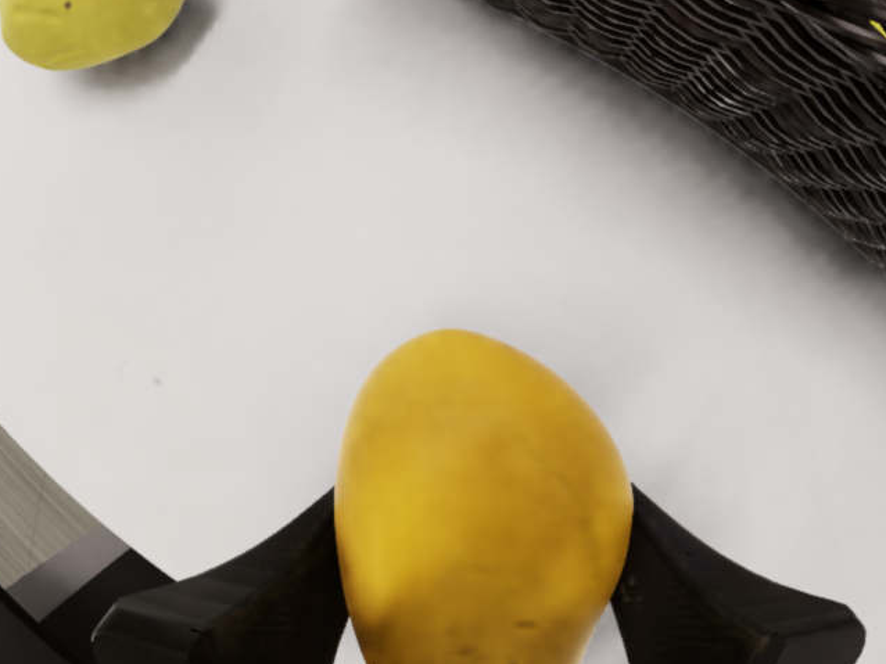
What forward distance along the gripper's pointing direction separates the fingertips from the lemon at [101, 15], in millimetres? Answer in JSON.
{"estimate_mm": 20}

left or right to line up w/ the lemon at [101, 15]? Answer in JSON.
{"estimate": "left"}

